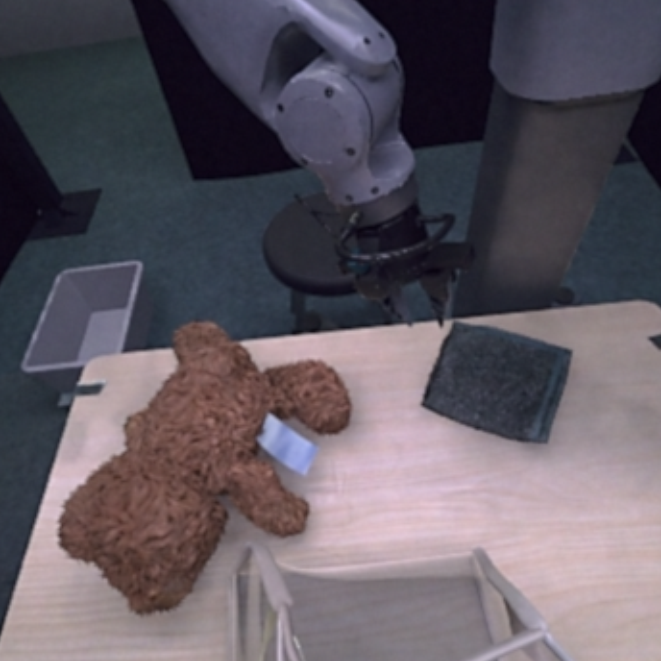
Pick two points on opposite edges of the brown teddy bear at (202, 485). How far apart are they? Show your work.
Physical size ≈ 28.5 cm
Edges: (126, 604), (282, 363)
Apparent size = √((282 − 126)² + (604 − 363)²) = 287 px
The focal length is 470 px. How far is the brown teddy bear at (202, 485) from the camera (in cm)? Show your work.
Depth = focal length × physical size ÷ apparent size = 470 × 28.5 ÷ 287 = 46.7 cm
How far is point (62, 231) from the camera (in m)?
1.95
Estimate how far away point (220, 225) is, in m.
1.85
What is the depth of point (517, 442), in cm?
53.6
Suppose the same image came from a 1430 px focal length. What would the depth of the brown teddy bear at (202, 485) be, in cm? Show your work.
Depth = focal length × physical size ÷ apparent size = 1430 × 28.5 ÷ 287 = 142.0 cm
